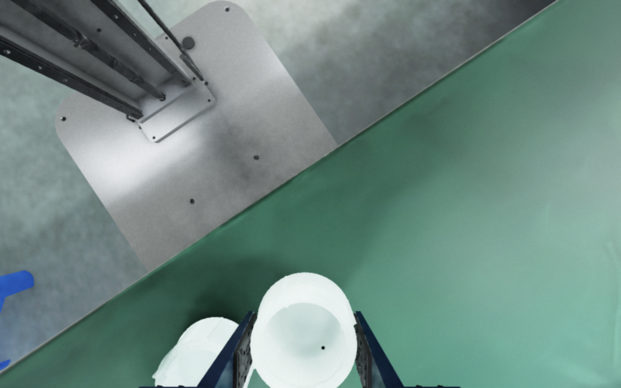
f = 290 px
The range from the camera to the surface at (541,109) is 255 millimetres.
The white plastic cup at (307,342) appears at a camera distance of 202 millimetres.
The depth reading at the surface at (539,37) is 256 millimetres.
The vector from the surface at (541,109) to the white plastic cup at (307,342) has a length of 277 millimetres.
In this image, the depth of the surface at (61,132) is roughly 661 millimetres.
